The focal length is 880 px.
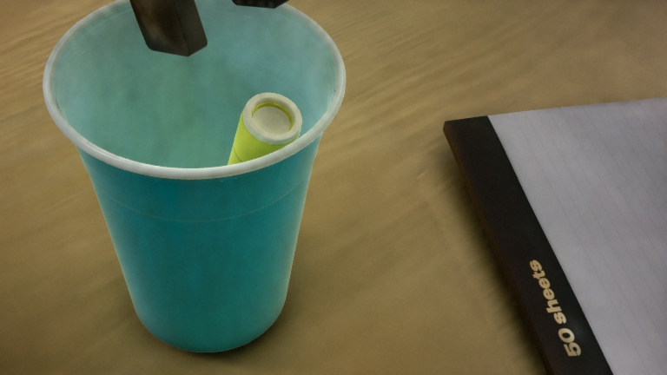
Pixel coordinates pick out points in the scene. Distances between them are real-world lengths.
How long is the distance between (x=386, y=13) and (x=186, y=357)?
258mm

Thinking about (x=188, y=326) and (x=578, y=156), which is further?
(x=578, y=156)

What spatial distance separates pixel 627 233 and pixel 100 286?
0.23 m

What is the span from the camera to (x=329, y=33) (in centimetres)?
50.0

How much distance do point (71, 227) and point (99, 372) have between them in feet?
0.25

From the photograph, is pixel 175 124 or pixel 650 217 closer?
pixel 175 124

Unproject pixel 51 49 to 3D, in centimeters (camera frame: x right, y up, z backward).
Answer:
(-15.2, 7.5, -47.3)

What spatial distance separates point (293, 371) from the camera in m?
0.34

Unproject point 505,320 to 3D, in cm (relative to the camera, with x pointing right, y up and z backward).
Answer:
(7.2, -5.6, -36.8)

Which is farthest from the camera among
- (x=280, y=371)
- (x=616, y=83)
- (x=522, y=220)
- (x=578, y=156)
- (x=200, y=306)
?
(x=616, y=83)

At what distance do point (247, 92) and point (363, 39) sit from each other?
0.17 m

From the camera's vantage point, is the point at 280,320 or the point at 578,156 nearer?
the point at 280,320

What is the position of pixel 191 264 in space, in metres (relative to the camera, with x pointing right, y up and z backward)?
(-0.048, -0.026, -0.295)

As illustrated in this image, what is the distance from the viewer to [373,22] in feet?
1.67

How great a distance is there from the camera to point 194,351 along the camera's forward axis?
0.35 metres

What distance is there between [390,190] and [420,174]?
1.9 centimetres

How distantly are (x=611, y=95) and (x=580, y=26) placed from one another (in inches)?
2.48

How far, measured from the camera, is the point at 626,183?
1.345 ft

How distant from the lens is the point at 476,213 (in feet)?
1.34

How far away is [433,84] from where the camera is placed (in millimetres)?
474

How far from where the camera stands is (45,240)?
38.1 cm

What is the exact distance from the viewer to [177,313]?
1.058 feet

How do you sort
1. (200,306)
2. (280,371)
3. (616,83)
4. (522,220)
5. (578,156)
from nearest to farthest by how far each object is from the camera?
(200,306) → (280,371) → (522,220) → (578,156) → (616,83)
